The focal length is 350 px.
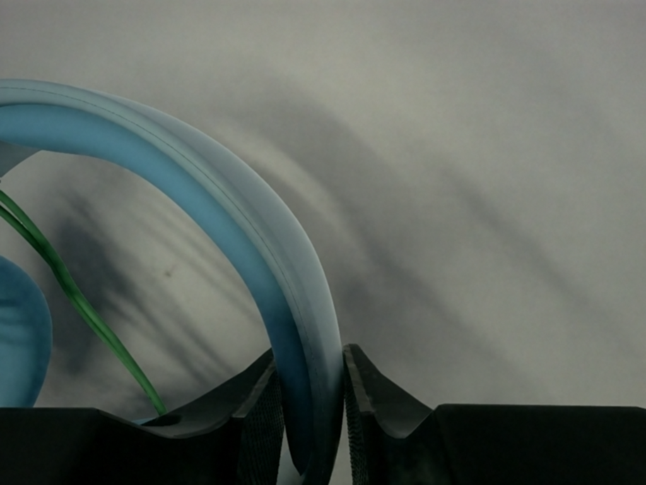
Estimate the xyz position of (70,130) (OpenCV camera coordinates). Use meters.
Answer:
(-0.068, -0.030, 0.095)

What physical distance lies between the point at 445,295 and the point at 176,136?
0.546ft

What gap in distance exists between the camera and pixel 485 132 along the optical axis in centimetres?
18.8

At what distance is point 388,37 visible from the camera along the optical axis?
0.588 ft

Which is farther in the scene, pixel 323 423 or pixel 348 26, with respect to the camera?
pixel 348 26

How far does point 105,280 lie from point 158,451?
0.186m

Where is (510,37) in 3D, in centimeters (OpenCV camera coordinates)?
(9.6, -10.4, 18.0)

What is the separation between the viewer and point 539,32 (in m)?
0.180

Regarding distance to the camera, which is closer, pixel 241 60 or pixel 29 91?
pixel 29 91

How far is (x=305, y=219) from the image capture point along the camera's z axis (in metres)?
0.194

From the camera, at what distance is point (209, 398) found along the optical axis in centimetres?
8.4

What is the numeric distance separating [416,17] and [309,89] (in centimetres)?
6.4

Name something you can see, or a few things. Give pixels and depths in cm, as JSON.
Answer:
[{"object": "light blue headphones", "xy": [113, 126], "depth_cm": 9.3}]

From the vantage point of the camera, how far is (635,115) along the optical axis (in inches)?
7.37

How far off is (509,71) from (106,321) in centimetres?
25.9

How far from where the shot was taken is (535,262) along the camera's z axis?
0.657 feet

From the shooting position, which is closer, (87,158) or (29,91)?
(29,91)

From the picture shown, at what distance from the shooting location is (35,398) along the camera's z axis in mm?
158
